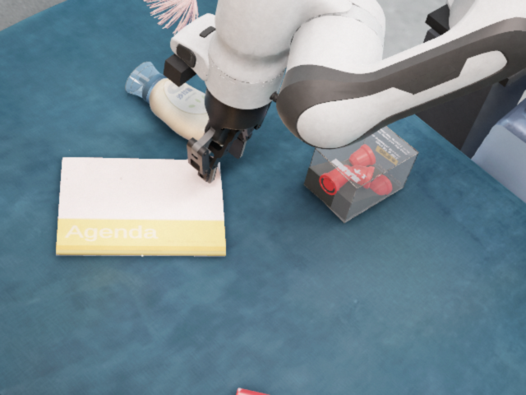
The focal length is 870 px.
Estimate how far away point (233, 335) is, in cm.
102.3
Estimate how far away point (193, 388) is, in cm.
97.6
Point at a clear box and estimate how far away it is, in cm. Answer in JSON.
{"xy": [354, 179], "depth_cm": 109.0}
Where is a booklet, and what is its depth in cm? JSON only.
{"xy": [113, 215], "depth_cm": 108.9}
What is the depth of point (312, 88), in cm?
82.7
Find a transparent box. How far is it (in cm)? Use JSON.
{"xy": [321, 188], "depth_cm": 114.1}
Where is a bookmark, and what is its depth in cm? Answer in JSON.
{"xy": [193, 9], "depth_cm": 108.8}
